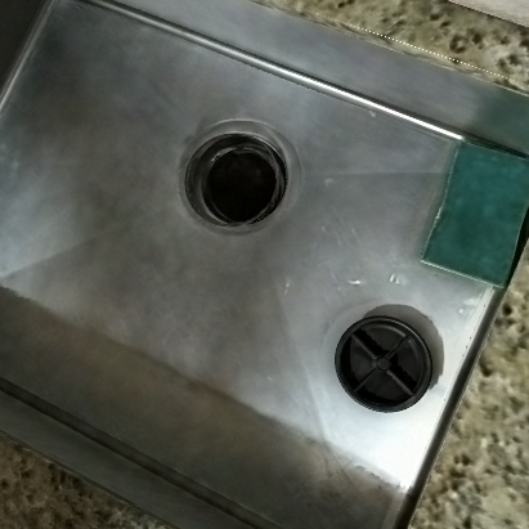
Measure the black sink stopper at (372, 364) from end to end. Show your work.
True size ≈ 8.1 cm
Endpoints: (334, 364), (432, 364)
Size in the image = 432 - 334 = 98 px
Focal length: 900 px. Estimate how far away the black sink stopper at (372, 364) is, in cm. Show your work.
Depth = focal length × true size / size in the image = 900 × 8.1 / 98 = 74.4 cm
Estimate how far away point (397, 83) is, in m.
0.77
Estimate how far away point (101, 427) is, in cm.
82.5
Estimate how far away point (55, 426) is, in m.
0.80
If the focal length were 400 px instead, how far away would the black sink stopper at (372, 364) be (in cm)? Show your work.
Depth = focal length × true size / size in the image = 400 × 8.1 / 98 = 33.1 cm
